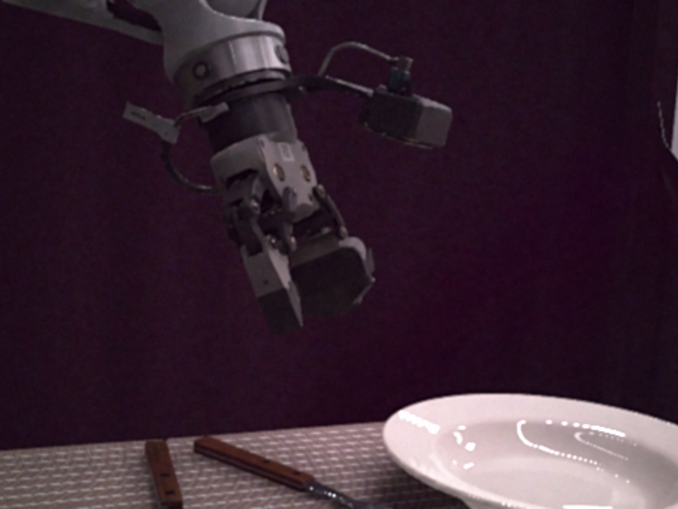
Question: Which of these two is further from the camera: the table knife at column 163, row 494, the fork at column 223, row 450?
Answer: The fork is further away.

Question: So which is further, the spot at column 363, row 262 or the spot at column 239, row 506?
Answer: The spot at column 363, row 262 is further.

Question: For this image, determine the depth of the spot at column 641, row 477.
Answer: About 20.9 inches.

